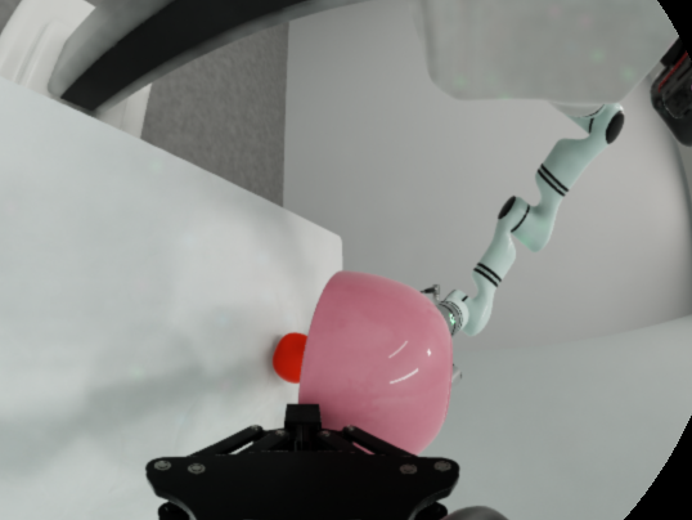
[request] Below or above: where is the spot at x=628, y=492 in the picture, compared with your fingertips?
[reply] below
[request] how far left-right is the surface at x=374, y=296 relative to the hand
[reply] 3.9 cm to the right
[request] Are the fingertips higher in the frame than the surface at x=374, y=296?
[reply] no
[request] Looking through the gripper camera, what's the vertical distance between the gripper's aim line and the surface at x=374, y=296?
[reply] 5.8 cm up
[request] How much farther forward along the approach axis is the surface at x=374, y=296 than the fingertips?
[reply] 1.9 cm
